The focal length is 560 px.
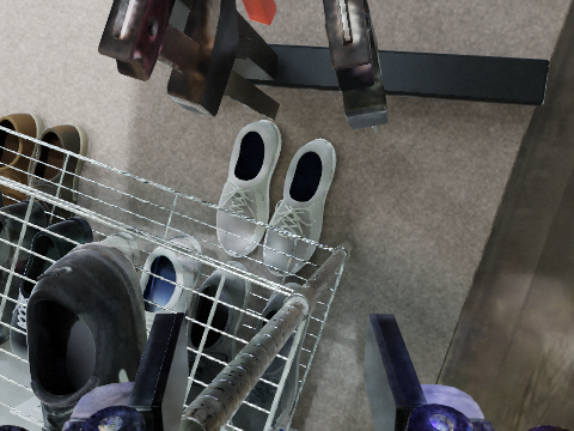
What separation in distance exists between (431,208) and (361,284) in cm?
20.1

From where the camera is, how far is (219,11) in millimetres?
302

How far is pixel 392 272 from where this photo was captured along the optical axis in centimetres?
111.6

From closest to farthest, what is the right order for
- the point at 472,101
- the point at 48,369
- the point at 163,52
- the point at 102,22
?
1. the point at 163,52
2. the point at 48,369
3. the point at 472,101
4. the point at 102,22

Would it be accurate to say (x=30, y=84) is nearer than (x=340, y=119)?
No

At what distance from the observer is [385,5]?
3.587ft

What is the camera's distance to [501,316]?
1.089m

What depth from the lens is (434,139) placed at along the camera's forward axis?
42.86 inches

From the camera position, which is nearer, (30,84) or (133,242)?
(133,242)

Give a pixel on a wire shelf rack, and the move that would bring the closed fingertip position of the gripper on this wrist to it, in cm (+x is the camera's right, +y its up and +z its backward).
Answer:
(285, 321), offset (0.2, -5.3, -31.3)

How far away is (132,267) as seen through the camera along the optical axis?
58.5 cm

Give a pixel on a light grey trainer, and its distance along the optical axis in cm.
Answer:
(306, 165), 110.6 cm

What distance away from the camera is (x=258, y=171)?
1126mm

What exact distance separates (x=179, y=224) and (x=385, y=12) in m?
0.598

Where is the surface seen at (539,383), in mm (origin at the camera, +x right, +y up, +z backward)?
(479, -319, -1082)

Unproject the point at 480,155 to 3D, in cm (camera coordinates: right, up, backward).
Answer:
(36.4, 11.4, -107.4)

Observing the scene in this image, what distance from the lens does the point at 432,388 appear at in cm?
12.4

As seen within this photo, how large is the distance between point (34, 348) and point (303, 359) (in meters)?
0.719

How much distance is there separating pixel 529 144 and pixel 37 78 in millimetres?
1045
